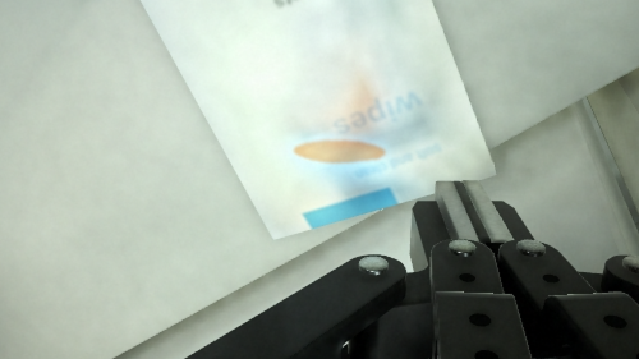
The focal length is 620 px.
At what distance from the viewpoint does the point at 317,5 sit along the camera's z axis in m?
0.277

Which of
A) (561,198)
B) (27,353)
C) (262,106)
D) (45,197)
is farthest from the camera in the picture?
(27,353)

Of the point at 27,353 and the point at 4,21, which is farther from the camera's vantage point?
the point at 27,353

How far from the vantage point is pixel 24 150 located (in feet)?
1.192

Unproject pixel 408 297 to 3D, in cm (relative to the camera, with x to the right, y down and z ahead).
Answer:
(1.7, 2.2, 11.8)

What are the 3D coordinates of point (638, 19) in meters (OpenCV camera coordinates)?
(0.134, -0.067, 0.257)

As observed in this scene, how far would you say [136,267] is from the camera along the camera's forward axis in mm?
386

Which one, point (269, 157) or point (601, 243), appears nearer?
point (601, 243)

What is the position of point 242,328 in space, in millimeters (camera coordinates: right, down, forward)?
(-13, 24, 100)

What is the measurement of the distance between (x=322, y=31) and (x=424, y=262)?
172 millimetres

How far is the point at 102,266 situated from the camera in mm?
392

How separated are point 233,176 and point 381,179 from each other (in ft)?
0.273

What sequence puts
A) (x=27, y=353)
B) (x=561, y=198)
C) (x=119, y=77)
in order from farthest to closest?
(x=27, y=353) > (x=119, y=77) > (x=561, y=198)

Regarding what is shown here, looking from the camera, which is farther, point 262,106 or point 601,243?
point 262,106

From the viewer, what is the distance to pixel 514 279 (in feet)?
0.375

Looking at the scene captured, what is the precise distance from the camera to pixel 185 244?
368mm

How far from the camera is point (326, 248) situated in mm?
402

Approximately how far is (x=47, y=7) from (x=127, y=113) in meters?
0.066

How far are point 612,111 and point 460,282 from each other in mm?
248

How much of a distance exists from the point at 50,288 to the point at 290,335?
0.362m

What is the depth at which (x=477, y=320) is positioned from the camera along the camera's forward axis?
9.2cm

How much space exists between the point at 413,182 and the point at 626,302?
0.215 metres

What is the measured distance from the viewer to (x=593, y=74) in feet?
0.890
